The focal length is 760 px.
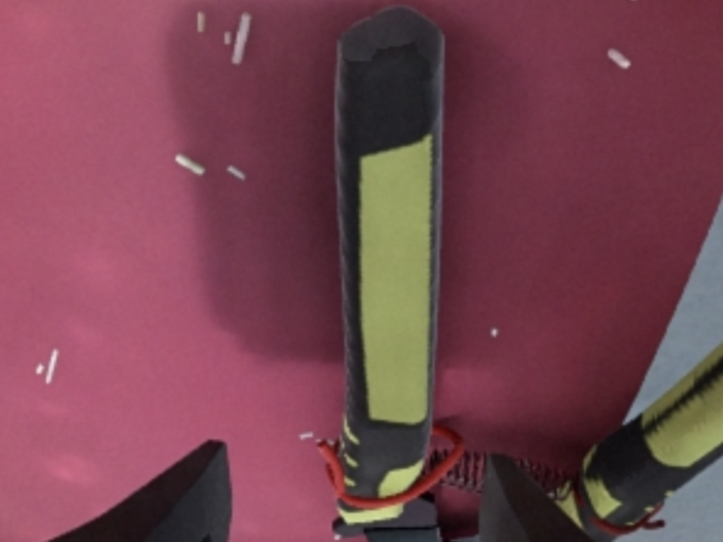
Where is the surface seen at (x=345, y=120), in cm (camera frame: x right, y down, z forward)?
(-0.2, -2.0, 10.1)

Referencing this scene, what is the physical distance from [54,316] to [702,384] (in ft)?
0.433

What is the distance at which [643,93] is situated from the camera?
11.1cm

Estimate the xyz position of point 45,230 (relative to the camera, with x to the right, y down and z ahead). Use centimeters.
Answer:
(-6.0, -0.7, 13.6)

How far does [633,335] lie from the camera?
5.68 inches

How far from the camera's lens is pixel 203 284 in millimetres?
142

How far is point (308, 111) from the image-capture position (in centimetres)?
11.7

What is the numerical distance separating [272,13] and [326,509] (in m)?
0.127

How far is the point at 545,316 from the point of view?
5.59 inches

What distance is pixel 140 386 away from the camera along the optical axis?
16.2cm

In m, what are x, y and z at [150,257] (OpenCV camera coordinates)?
(-0.039, -0.002, 0.138)

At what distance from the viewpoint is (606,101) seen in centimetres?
11.3

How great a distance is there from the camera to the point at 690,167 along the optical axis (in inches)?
4.69

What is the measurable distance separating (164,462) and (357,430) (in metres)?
0.063

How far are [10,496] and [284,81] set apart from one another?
15.5 cm

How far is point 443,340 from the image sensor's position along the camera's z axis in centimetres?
14.7
